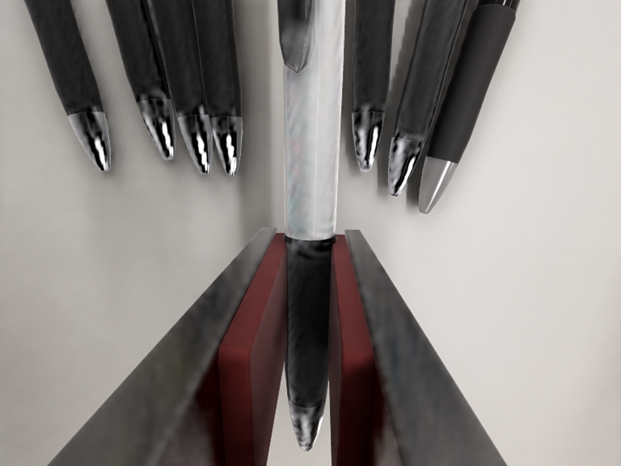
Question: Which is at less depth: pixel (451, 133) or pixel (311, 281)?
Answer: pixel (311, 281)

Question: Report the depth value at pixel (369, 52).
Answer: 0.083 metres or so.

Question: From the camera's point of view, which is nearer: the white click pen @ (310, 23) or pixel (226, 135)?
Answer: The white click pen @ (310, 23) is the nearer one.

